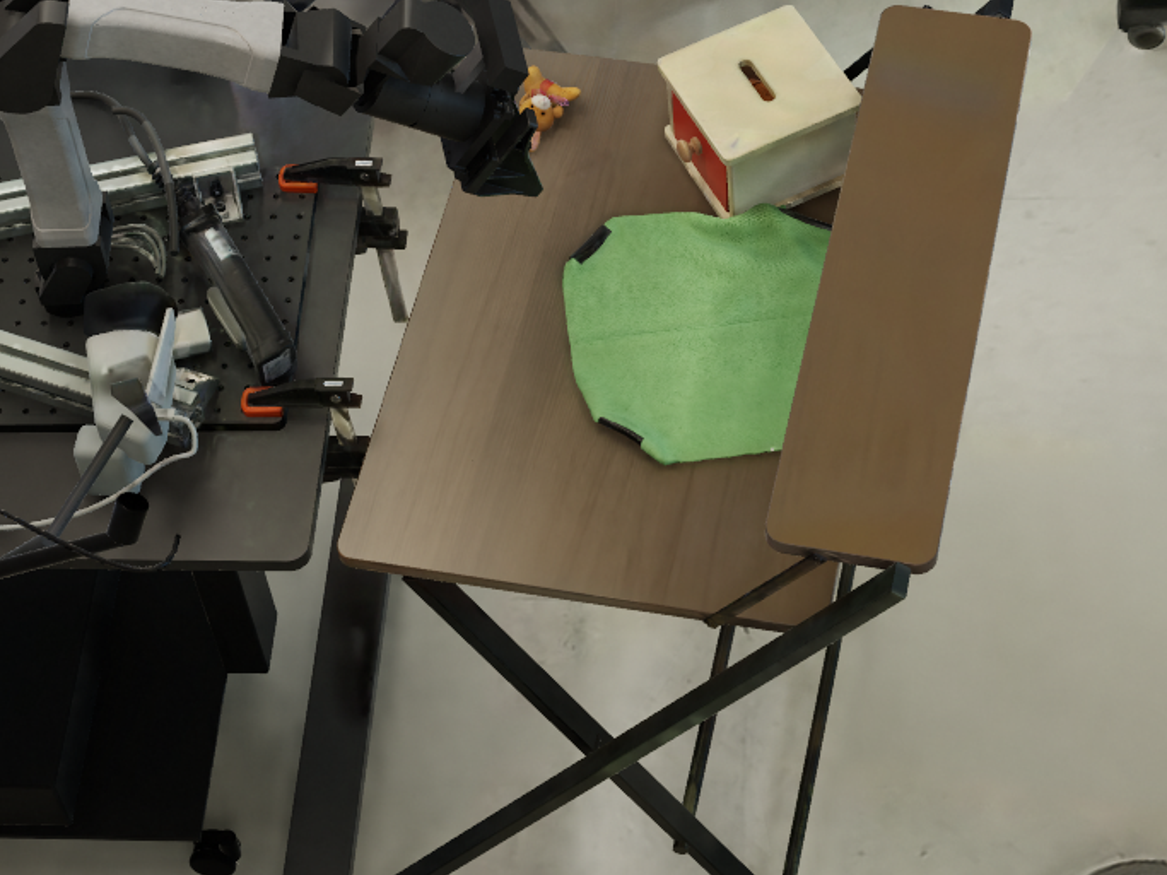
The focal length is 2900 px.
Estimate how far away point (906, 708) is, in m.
3.277
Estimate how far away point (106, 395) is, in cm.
256.4
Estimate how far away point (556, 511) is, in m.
2.615
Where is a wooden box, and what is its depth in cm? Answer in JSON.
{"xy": [718, 108], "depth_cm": 276.0}
